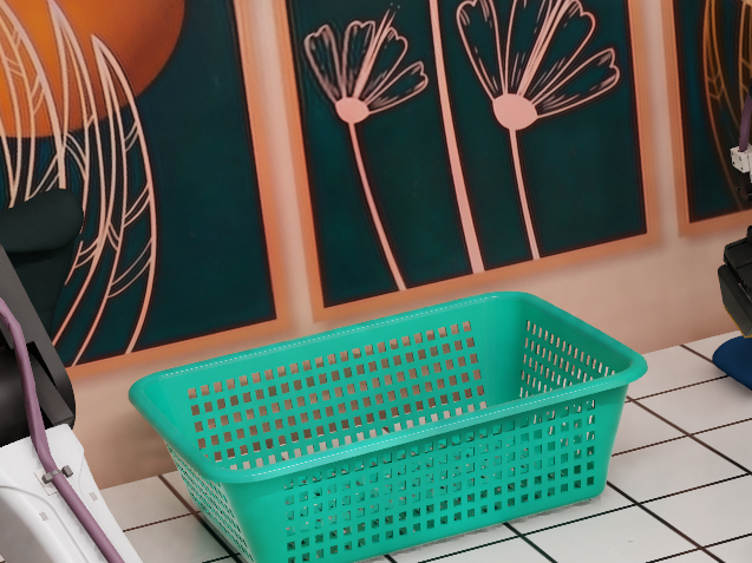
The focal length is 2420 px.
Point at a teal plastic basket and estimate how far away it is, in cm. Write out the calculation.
Pixel: (261, 541)
Edge pixels: (185, 485), (644, 374)
Apparent size = √((644 − 185)² + (485 − 374)²) = 472 px
True size ≈ 36.2 cm
Distance = focal length × true size ÷ apparent size = 2420 × 36.2 ÷ 472 = 185.6 cm
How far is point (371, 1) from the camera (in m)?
2.007
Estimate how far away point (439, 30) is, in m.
2.035
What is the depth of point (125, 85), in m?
1.956
